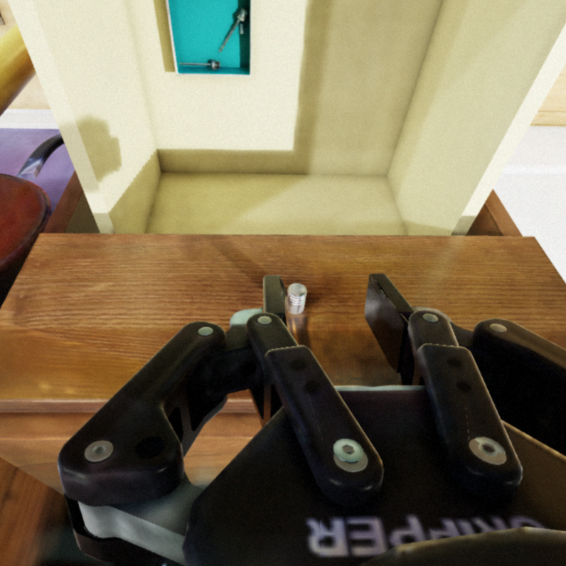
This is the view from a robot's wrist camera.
The teal box at [215, 1] sits 13.0 in from the camera.
The spot at pixel [505, 466] sits 2.8 in from the camera.
The spot at pixel [356, 514] sits 2.6 in from the camera.
The spot at pixel [140, 88] sits 14.6 in from the camera.
The spot at pixel [564, 89] sits 47.7 in from the camera.
